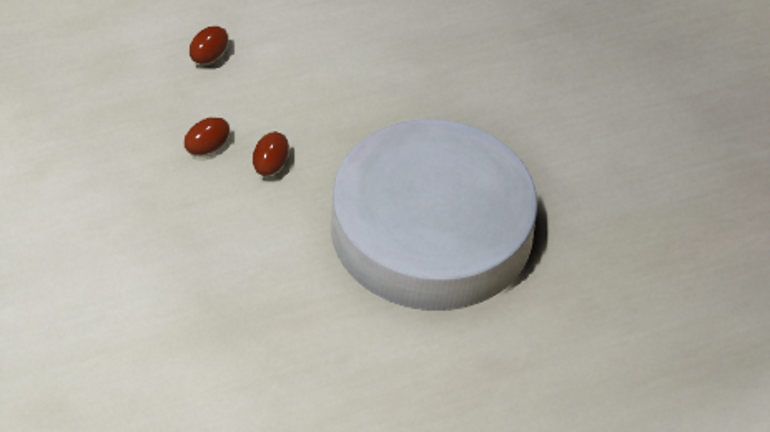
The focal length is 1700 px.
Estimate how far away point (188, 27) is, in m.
0.366
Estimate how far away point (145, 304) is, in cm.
31.8
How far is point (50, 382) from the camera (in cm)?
30.6
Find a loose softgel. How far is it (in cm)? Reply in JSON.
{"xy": [215, 47], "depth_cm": 35.6}
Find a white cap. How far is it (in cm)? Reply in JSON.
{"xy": [464, 220], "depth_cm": 32.4}
